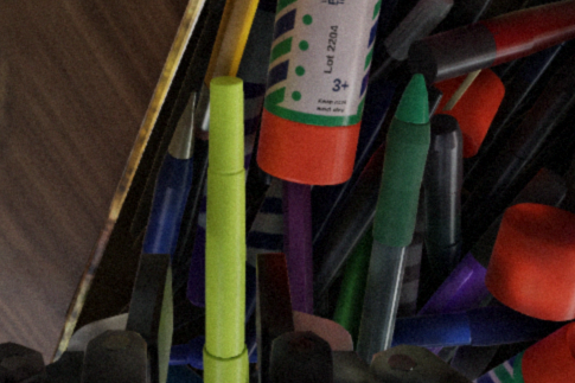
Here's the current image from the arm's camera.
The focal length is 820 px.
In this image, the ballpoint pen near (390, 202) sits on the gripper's right.
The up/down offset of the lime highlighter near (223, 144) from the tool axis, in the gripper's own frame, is 3.4 cm up.
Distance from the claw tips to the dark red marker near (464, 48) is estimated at 8.9 cm.
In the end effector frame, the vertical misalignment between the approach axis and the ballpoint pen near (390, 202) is 1.7 cm up.
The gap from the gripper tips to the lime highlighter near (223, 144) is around 3.6 cm.
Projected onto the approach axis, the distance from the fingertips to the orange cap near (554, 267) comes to 0.6 cm.
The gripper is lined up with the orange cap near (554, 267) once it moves 8.7 cm to the right and 0.3 cm up.
